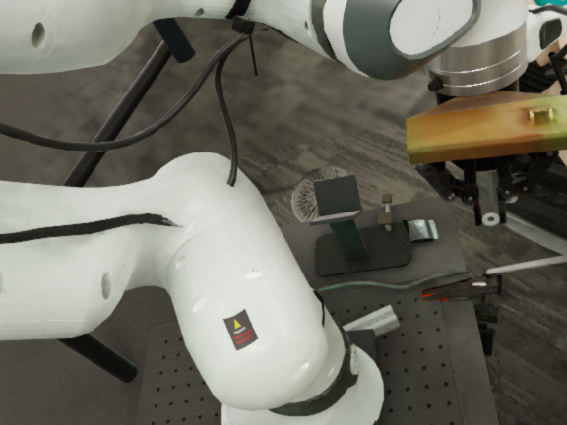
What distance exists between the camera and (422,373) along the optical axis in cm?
75.2

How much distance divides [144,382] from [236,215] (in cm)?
52.7

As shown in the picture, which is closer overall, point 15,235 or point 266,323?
point 15,235

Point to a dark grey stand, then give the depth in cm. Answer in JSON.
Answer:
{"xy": [387, 241], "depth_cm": 90.4}

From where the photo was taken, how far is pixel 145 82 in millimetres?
875

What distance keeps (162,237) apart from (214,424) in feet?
1.48

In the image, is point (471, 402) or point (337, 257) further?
point (337, 257)

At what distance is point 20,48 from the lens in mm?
295

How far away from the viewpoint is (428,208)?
0.92m

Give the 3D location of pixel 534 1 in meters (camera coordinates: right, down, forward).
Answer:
(0.285, -0.240, 0.636)

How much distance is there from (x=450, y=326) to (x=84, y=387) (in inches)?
23.41

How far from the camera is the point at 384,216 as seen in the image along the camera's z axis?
0.90 meters

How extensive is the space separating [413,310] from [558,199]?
0.45m

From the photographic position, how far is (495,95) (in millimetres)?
467

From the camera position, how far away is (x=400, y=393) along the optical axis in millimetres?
747

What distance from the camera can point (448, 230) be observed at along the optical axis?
884mm

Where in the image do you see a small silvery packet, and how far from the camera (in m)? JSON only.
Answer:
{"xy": [412, 227], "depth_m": 0.902}

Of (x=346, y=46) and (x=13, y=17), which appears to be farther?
(x=346, y=46)

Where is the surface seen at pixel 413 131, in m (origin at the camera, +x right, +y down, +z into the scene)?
(0.107, -0.066, 0.462)
